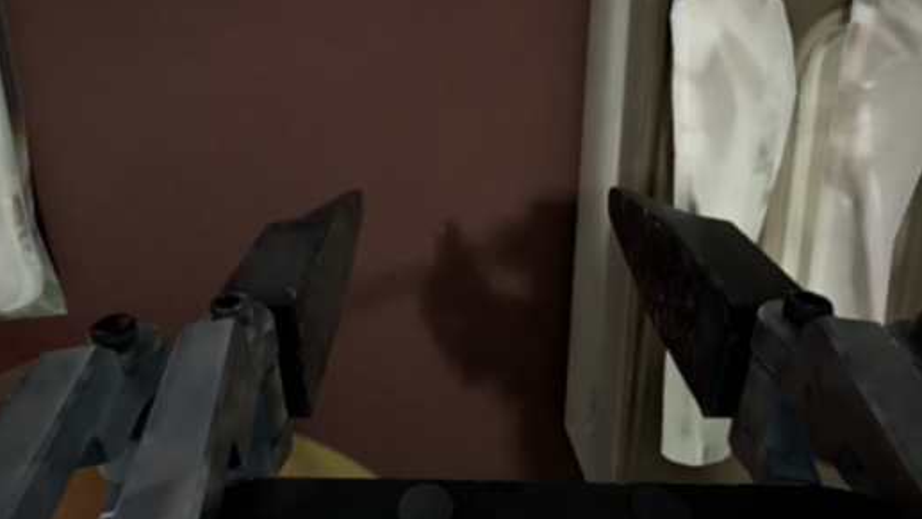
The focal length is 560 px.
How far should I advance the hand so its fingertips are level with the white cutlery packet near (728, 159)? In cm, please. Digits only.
2.1

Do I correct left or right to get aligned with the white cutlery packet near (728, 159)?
right

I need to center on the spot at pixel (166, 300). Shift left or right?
left

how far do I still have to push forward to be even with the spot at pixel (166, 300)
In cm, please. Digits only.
9.8

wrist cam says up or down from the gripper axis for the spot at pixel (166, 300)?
down

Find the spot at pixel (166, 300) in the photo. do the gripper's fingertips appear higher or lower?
higher

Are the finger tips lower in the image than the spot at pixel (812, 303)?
no

